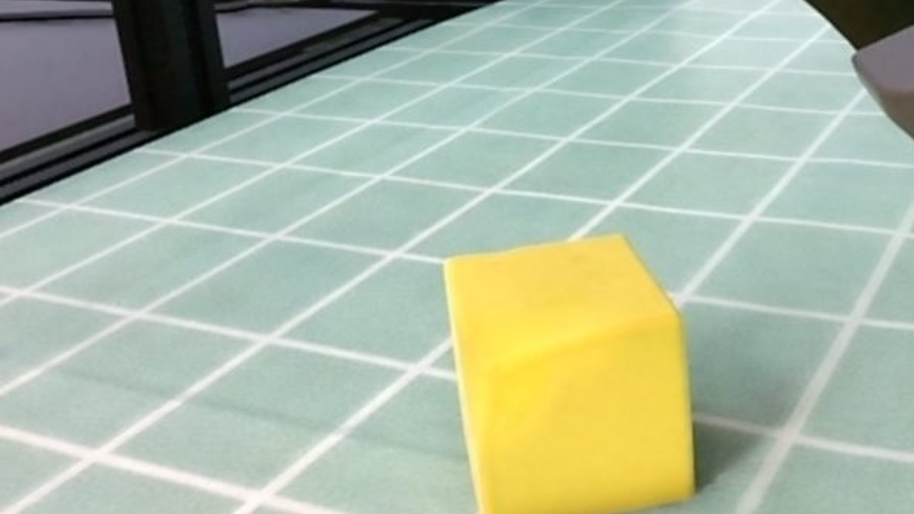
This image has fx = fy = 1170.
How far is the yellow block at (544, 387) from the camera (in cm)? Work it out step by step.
Actual size ≈ 3.6 cm
Edges: (460, 399), (686, 367)
Apparent size = √((686 − 460)² + (399 − 367)²) = 228 px
Depth = focal length × actual size ÷ apparent size = 1170 × 3.6 ÷ 228 = 18.5 cm
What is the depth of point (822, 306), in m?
0.25
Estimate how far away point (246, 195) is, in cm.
34.3
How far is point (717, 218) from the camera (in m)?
0.30
